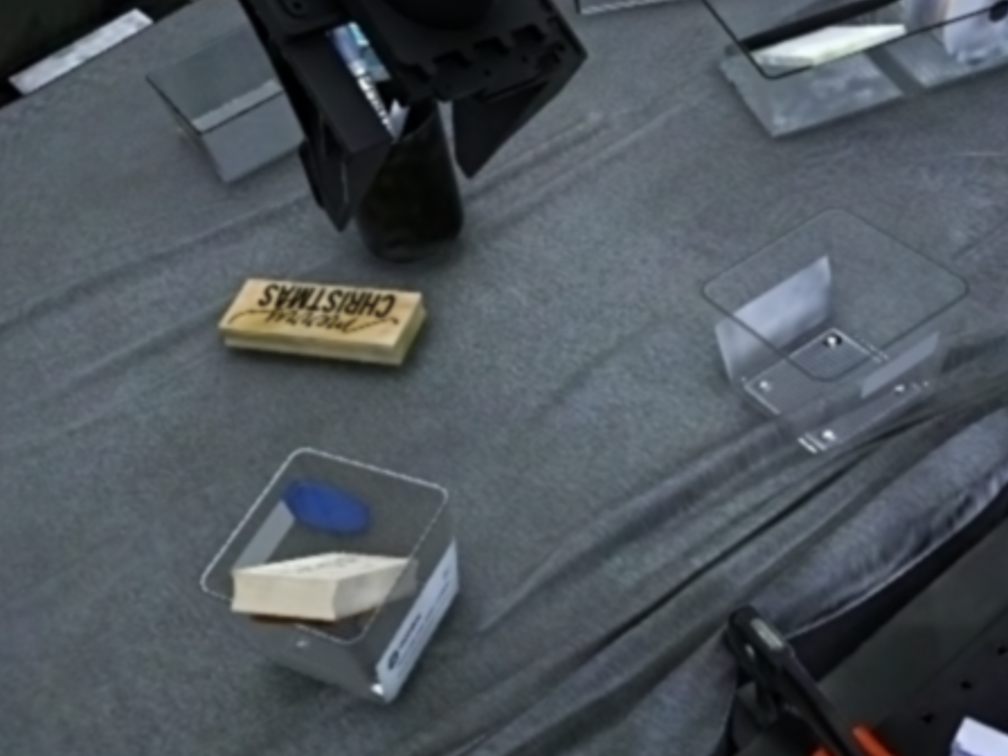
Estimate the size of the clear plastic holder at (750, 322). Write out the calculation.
Physical size ≈ 12.8 cm
Opposite edges: (736, 389), (940, 263)
Apparent size = √((940 − 736)² + (389 − 263)²) = 240 px
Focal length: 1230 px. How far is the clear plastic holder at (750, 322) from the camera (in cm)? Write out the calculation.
Distance from the camera = focal length × physical size ÷ apparent size = 1230 × 12.8 ÷ 240 = 65.6 cm
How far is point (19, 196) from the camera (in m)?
1.080
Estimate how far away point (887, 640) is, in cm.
60.4
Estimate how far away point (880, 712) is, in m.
0.580
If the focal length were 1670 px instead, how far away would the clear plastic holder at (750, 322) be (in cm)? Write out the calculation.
Distance from the camera = focal length × physical size ÷ apparent size = 1670 × 12.8 ÷ 240 = 89.1 cm
